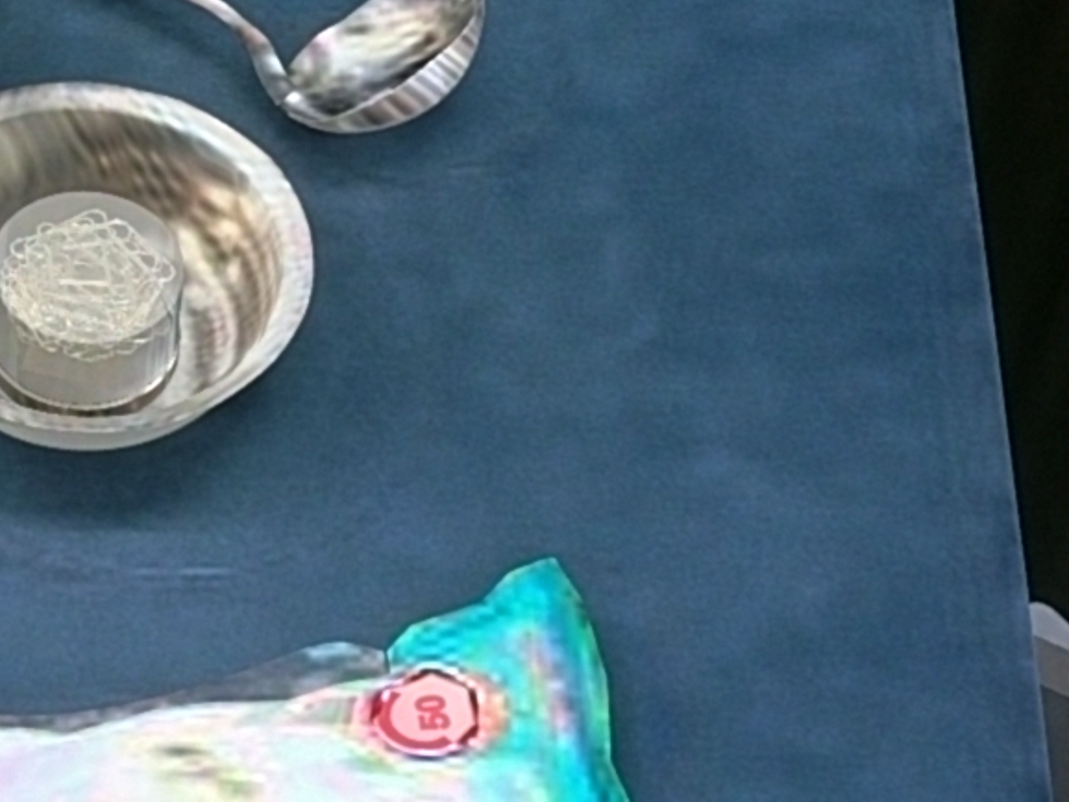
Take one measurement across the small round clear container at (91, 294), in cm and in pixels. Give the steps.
Physical span ≈ 6.5 cm
Edges: (78, 406), (91, 192)
Span in the image = √((91 − 78)² + (406 − 192)²) = 214 px
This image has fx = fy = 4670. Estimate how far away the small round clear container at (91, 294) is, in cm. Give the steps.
Depth = focal length × physical span ÷ span in the image = 4670 × 6.5 ÷ 214 = 141.8 cm
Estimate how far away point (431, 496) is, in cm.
138.5
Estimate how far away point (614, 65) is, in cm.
150.4
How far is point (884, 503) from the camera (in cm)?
139.4
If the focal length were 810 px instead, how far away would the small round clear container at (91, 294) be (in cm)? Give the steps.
Depth = focal length × physical span ÷ span in the image = 810 × 6.5 ÷ 214 = 24.6 cm
